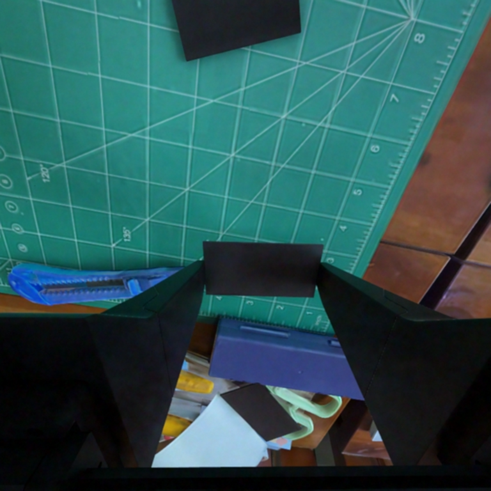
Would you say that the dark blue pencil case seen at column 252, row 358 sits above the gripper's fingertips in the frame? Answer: No.
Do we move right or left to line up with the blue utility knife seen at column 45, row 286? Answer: The blue utility knife seen at column 45, row 286 is positioned to the gripper's left.
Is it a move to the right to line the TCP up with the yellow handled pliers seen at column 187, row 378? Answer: No
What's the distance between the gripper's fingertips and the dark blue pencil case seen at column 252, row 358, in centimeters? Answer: The gap from the gripper tips to the dark blue pencil case seen at column 252, row 358 is around 9.8 centimeters.
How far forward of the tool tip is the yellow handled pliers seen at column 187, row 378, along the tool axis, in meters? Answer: Depth-wise, along the approach, the yellow handled pliers seen at column 187, row 378 lies in front of the fingers by 0.035 meters.
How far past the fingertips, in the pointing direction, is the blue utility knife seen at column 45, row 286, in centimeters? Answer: The axial distance from the jaws to the blue utility knife seen at column 45, row 286 is 4.3 centimeters.
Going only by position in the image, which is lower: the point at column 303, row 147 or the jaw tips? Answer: In the image, the jaw tips appear lower than the point at column 303, row 147.
